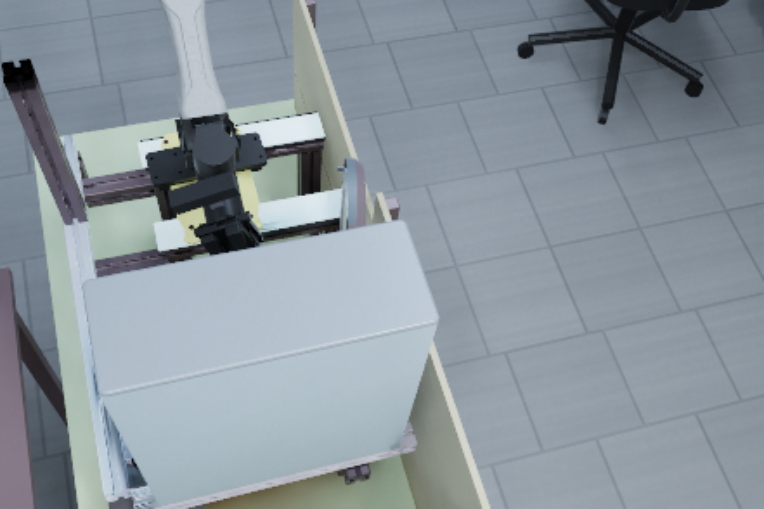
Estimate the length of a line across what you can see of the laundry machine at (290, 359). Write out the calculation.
True span ≈ 37.2 cm
Opposite edges: (100, 397), (434, 331)
Span in pixels = √((434 − 100)² + (397 − 331)²) = 340 px
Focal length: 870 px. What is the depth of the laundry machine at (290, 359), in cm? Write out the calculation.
Distance from the camera = focal length × true span / span in pixels = 870 × 37.2 / 340 = 95.2 cm
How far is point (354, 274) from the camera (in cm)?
99.1
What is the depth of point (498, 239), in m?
2.65
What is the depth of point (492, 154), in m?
2.80
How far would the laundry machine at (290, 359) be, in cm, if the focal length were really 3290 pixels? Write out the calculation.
Distance from the camera = focal length × true span / span in pixels = 3290 × 37.2 / 340 = 360.0 cm
